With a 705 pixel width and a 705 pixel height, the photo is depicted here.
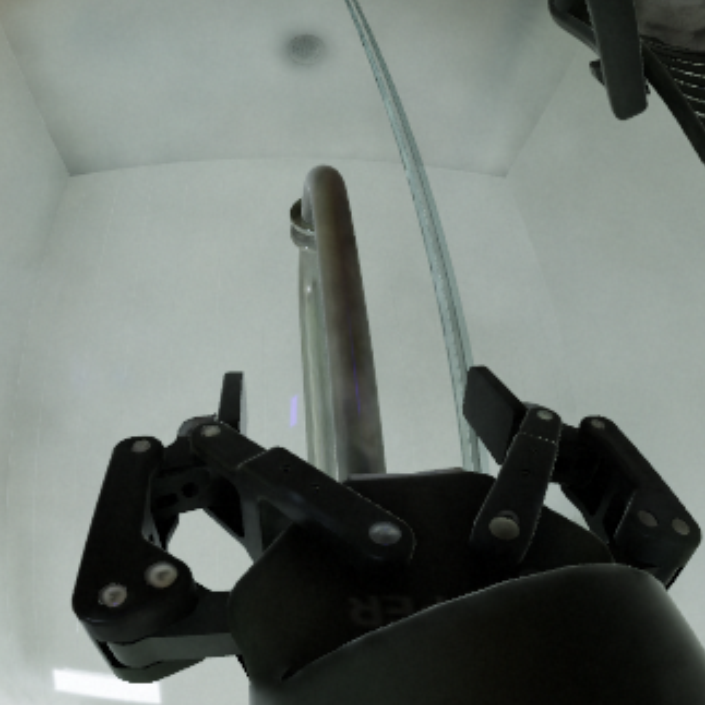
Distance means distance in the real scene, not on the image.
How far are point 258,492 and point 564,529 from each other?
0.227ft

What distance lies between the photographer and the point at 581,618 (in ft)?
0.11

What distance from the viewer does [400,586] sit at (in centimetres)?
7.0

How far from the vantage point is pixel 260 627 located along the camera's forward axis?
60 millimetres

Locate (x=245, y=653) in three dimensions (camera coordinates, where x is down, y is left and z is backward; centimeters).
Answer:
(5.0, 1.6, -5.8)

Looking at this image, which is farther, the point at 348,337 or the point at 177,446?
the point at 348,337

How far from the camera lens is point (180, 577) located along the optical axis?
6.5 centimetres

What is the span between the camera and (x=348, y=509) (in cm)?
7.9

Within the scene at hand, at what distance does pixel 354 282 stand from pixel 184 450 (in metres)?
0.10

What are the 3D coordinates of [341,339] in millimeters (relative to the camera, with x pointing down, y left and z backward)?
(-5, 4, -170)

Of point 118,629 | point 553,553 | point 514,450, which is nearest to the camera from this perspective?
point 118,629

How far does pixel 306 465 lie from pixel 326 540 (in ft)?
0.06

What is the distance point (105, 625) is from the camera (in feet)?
0.17

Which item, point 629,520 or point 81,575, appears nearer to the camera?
point 81,575

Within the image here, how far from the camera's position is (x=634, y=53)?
0.33 metres

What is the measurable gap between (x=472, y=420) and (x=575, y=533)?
83 millimetres

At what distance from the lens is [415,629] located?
0.04 meters
